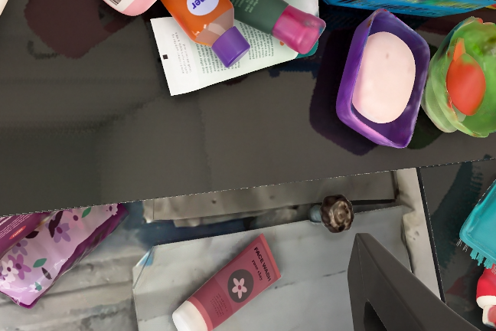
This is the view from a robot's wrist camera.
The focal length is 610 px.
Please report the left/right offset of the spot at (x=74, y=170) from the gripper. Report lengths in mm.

left 75 millimeters

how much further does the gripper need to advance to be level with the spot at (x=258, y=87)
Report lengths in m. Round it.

about 0.33 meters

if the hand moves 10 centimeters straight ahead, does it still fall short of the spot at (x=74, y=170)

yes

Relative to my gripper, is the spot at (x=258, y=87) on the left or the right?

right

